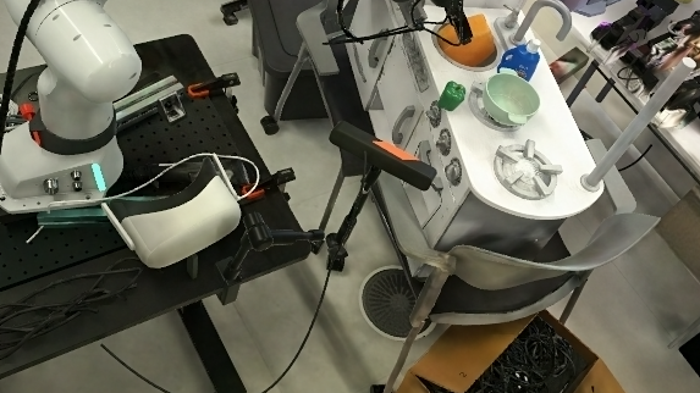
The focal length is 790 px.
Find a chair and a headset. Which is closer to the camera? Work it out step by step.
Chair: at (522, 286), depth ≈ 194.2 cm
Headset: at (159, 226), depth ≈ 125.4 cm
Comparison: 125.4 < 194.2
Answer: headset
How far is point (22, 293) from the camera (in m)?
1.308
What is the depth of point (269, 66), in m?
2.379
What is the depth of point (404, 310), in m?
2.324
